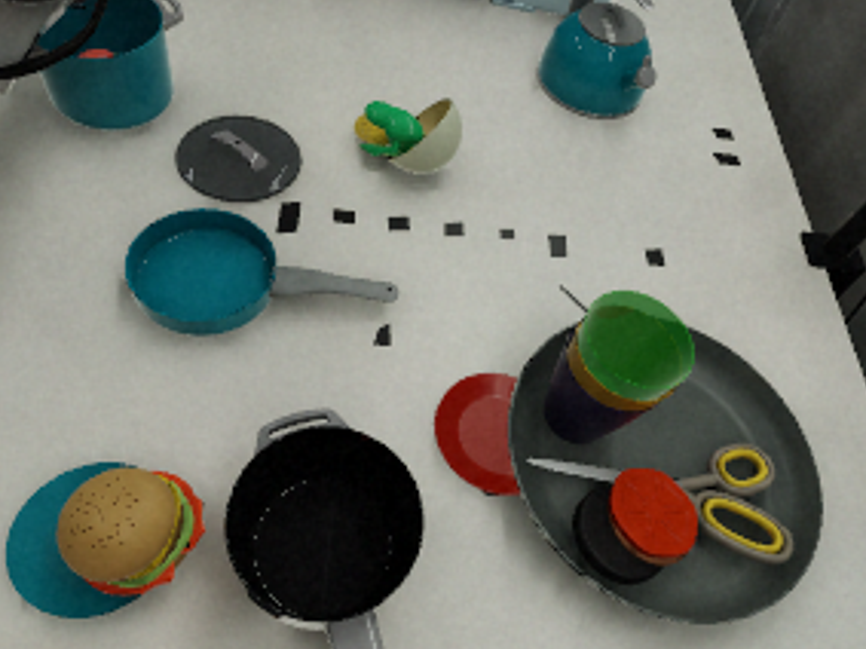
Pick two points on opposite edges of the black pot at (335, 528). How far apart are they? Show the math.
Real size ≈ 10.3 cm
Opposite edges: (236, 574), (397, 588)
Size in the image = √((397 - 236)² + (588 - 574)²) = 162 px
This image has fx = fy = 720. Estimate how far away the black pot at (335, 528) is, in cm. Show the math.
Depth = focal length × real size / size in the image = 720 × 10.3 / 162 = 45.8 cm
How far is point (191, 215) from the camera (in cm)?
59.4
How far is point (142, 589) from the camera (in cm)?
42.9
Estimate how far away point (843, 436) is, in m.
0.61
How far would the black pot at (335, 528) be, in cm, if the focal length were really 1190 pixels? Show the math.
Depth = focal length × real size / size in the image = 1190 × 10.3 / 162 = 75.7 cm
